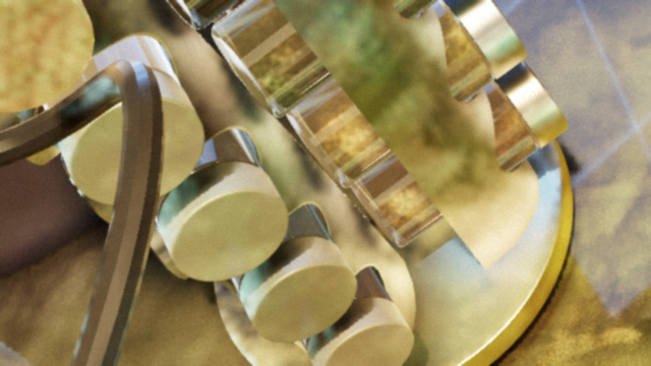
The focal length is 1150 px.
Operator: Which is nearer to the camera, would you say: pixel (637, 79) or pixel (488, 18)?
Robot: Pixel (488, 18)
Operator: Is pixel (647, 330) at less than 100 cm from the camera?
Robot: Yes
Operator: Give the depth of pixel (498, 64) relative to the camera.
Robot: Approx. 45.0 cm
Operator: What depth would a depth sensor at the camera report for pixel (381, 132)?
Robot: Approx. 43.1 cm
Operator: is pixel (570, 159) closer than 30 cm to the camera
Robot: No
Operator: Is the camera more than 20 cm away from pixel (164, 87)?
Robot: Yes
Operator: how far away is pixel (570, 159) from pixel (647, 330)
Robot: Approx. 10.0 cm
